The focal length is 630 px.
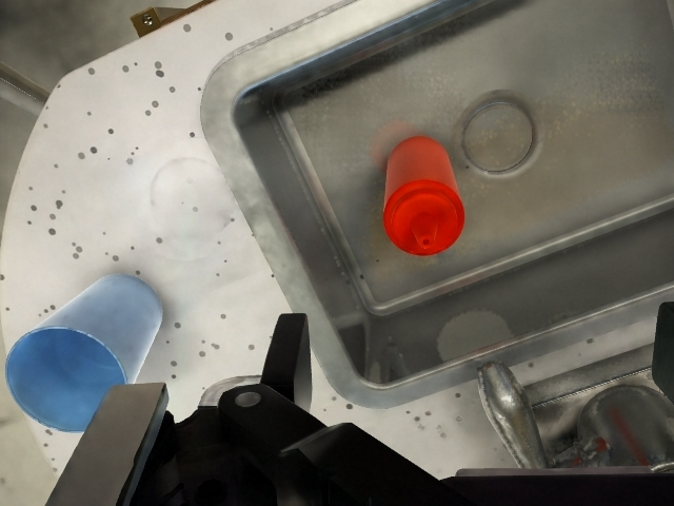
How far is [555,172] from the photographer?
1.143 ft

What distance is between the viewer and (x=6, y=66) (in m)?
0.71

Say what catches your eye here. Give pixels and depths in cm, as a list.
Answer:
- blue cup [104, 330]: 24.9 cm
- red sauce bottle [417, 163]: 28.9 cm
- faucet handle [517, 410]: 28.1 cm

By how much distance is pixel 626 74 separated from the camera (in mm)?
329

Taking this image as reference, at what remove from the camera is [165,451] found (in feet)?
0.35

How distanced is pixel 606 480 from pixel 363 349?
0.25 meters

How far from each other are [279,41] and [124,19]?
2.033 ft

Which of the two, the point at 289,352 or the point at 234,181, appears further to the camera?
the point at 234,181

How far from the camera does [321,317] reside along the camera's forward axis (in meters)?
0.31

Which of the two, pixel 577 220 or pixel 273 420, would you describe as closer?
pixel 273 420

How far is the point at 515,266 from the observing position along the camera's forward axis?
1.192 feet

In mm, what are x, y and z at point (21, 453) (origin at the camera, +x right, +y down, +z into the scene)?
(-518, 329, 1037)

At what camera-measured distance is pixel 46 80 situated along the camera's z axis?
2.707 feet

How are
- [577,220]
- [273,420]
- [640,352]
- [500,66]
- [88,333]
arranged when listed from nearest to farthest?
[273,420]
[88,333]
[640,352]
[500,66]
[577,220]

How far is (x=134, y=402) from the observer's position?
0.347 feet

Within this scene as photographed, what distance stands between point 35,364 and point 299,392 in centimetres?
18.0

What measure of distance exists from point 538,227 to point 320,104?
5.54 inches

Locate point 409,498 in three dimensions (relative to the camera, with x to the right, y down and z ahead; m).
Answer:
(0.009, 0.031, 0.080)
